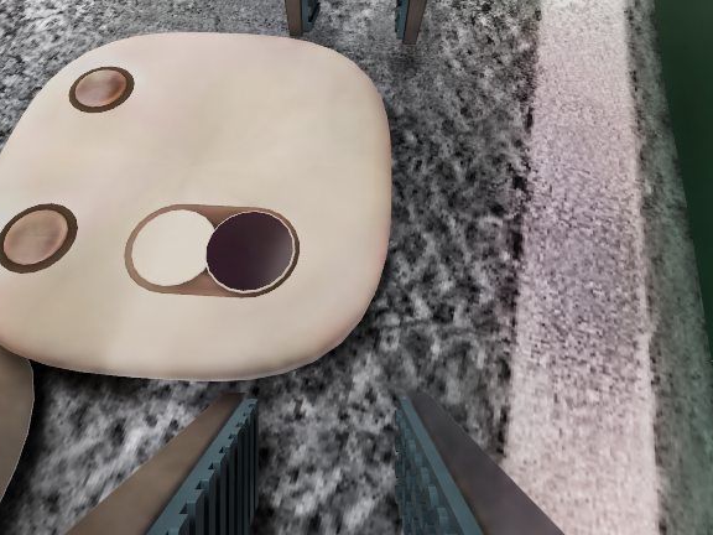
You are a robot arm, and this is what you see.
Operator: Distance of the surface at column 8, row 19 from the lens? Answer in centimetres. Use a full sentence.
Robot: In this image, the depth of the surface at column 8, row 19 is roughly 13.8 centimetres.
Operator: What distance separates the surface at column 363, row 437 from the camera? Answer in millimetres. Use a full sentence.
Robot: In this image, the depth of the surface at column 363, row 437 is roughly 86 millimetres.
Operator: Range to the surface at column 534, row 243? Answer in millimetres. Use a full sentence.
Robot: The distance from the camera to the surface at column 534, row 243 is 109 millimetres.
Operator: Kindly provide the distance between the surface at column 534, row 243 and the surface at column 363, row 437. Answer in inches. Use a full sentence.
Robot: The real-world distance between the surface at column 534, row 243 and the surface at column 363, row 437 is approximately 3.0 inches.
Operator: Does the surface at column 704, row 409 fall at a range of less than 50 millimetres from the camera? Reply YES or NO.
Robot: NO
